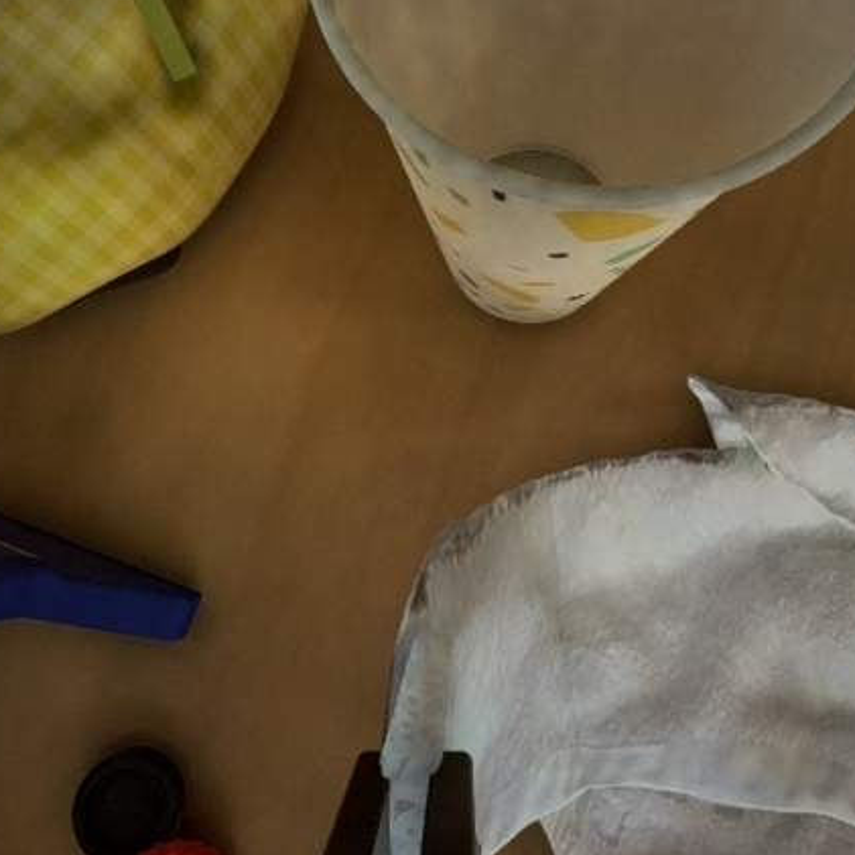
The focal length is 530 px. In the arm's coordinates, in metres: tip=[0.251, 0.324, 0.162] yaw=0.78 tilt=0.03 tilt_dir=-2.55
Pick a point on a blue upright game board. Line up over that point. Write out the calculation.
Blue upright game board: pixel (25, 579)
Going straight down, the gripper lands at: (442, 660)
Offset right in the image ~ -0.113 m
Offset up in the image ~ 0.029 m
Image right, in the arm's axes = (cos(yaw), sin(yaw)) = (cos(0.78), sin(0.78)) = (0.711, 0.703)
Image up, in the arm's axes = (-sin(yaw), cos(yaw)) = (-0.703, 0.711)
Move = offset right * image right + offset up * image up = -0.113 * (0.711, 0.703) + 0.029 * (-0.703, 0.711) = (-0.101, -0.059) m
New position = tip + move = (0.251, 0.324) + (-0.101, -0.059) = (0.150, 0.265) m
Length of the move = sqrt((-0.101)**2 + (-0.059)**2) = 0.117 m
Lined up already (within 0.02 m)? 0.117 >= 0.02, so no
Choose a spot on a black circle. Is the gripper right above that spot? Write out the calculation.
Black circle: pixel (112, 791)
Going straight down, the gripper lands at: (442, 660)
Offset right in the image ~ -0.100 m
Offset up in the image ~ -0.037 m
Image right, in the arm's axes = (cos(yaw), sin(yaw)) = (cos(0.78), sin(0.78)) = (0.711, 0.703)
Image up, in the arm's axes = (-sin(yaw), cos(yaw)) = (-0.703, 0.711)
Move = offset right * image right + offset up * image up = -0.100 * (0.711, 0.703) + (-0.037) * (-0.703, 0.711) = (-0.045, -0.097) m
New position = tip + move = (0.251, 0.324) + (-0.045, -0.097) = (0.206, 0.227) m
Length of the move = sqrt((-0.045)**2 + (-0.097)**2) = 0.107 m
Lined up (within 0.02 m)? 0.107 >= 0.02, so no
